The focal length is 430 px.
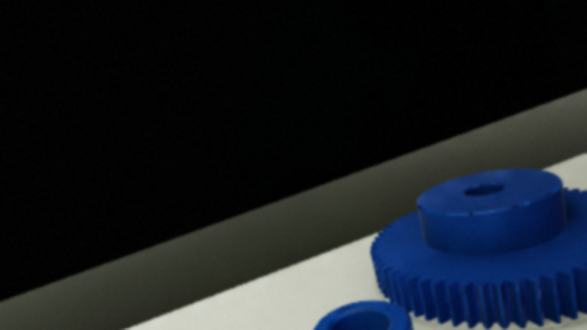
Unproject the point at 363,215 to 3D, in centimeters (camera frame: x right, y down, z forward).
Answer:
(3.2, 2.6, 20.3)

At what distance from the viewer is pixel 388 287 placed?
0.345 ft

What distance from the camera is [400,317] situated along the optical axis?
0.207ft

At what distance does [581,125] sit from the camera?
255 millimetres

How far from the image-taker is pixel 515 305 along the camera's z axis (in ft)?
0.276

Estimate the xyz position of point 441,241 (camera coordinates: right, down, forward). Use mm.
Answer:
(35, 19, 104)

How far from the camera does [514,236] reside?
0.095 m

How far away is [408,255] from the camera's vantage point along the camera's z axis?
10.8 cm

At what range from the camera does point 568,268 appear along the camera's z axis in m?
0.084

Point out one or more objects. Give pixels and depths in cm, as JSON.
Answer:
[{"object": "large blue gear", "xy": [560, 241], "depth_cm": 9.5}]

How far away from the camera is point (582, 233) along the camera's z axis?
9.6cm
